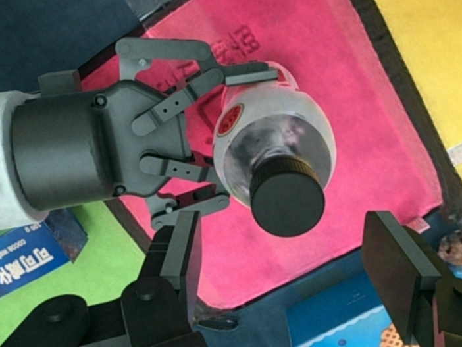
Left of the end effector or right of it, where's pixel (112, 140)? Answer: left
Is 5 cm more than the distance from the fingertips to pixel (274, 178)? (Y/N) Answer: Y
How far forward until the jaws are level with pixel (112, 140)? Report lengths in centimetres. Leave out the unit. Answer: 12.5
